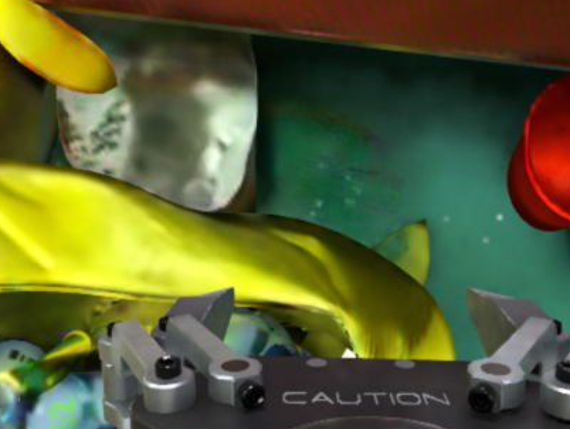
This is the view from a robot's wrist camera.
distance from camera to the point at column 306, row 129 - 98 centimeters
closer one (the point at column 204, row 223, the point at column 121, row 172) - the point at column 204, row 223
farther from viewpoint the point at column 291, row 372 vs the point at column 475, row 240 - the point at column 475, row 240
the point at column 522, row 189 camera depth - 85 centimeters
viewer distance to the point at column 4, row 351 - 56 centimeters
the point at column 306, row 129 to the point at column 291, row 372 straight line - 87 centimeters
